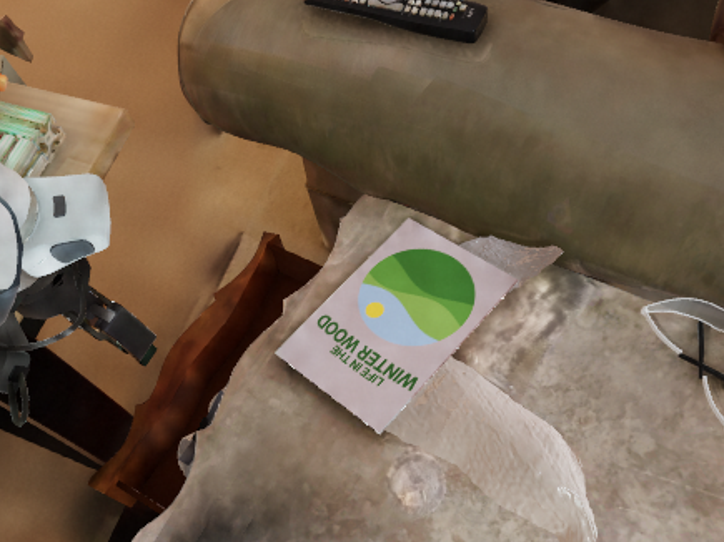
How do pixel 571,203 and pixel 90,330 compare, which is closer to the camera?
pixel 90,330
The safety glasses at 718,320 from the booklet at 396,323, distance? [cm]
32.0
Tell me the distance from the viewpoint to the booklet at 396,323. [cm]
81.2
